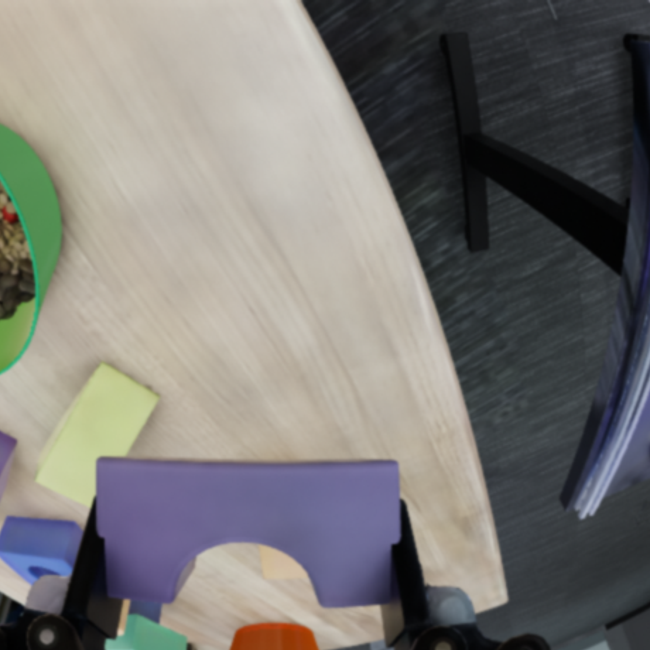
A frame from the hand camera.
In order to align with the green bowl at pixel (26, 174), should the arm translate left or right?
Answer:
left
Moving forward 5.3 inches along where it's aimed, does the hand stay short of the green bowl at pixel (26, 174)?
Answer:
no
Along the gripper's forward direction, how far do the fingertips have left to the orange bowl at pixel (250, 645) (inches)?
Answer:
1.9
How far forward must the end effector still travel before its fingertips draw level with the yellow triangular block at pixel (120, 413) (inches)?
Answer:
3.1
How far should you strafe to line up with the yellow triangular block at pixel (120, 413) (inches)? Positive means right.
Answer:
-2.9
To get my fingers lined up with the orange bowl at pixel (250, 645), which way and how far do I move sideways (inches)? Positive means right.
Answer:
-1.0
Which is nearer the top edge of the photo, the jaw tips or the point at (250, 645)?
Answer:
the jaw tips
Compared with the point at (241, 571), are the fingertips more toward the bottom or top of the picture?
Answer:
top
